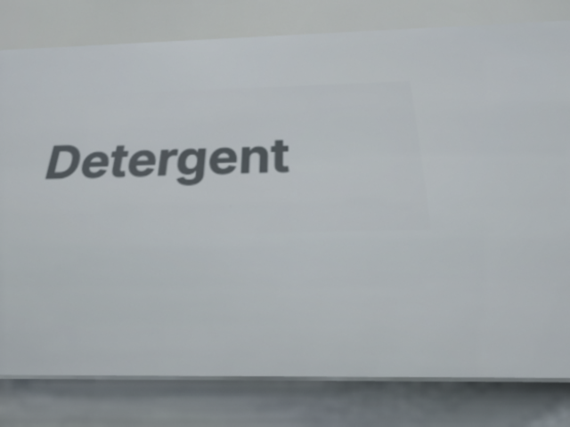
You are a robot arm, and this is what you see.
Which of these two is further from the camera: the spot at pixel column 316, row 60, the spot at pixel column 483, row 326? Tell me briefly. the spot at pixel column 316, row 60
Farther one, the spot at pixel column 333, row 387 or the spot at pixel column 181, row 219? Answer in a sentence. That would be the spot at pixel column 333, row 387.
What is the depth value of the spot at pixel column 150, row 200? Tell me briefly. 8.8 cm, roughly.
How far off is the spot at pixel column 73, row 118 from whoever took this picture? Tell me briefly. 9.8 cm, roughly.
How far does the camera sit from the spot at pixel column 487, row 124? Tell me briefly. Somewhere near 8.9 cm.
